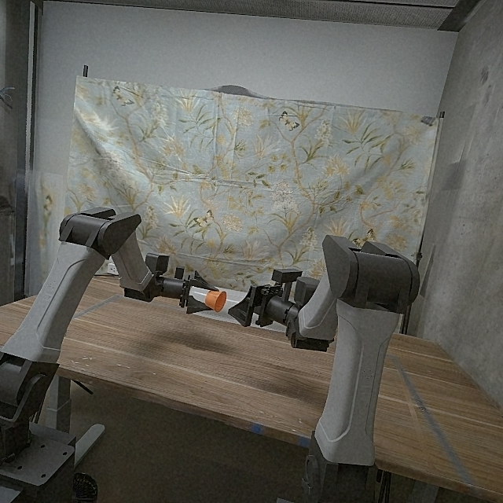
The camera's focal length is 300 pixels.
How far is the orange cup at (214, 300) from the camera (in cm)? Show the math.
Actual span ≈ 5.2 cm
Edge pixels: (211, 307), (220, 290)
Apparent span = √((220 − 211)² + (307 − 290)²) = 19 px
Depth = focal length × actual span / apparent span = 300 × 5.2 / 19 = 82.1 cm
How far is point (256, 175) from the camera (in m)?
1.273
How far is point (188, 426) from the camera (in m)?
1.711
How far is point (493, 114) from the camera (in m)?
1.166
